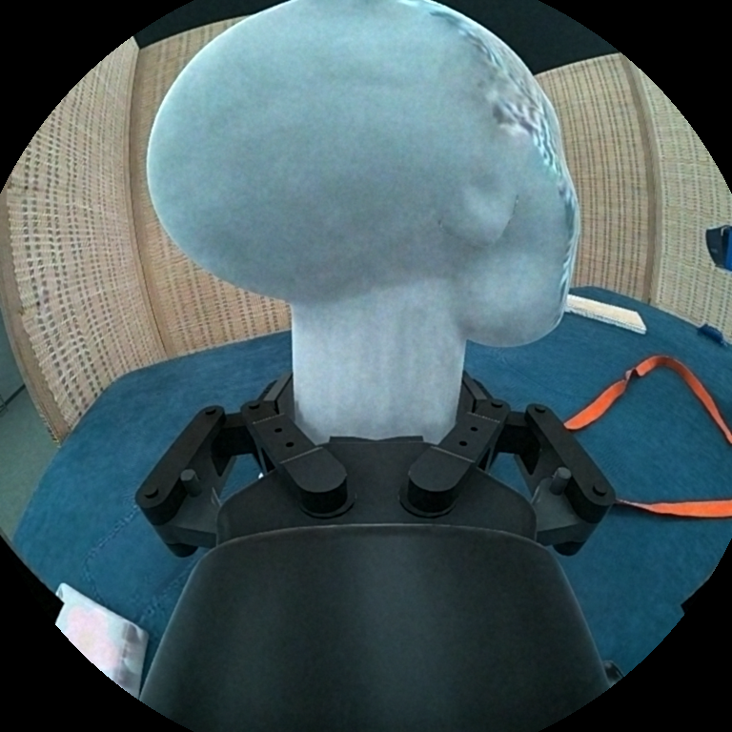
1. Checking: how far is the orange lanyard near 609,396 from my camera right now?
20.7 centimetres
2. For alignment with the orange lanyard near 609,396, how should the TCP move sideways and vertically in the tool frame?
24.3 centimetres to the right, 3.8 centimetres down
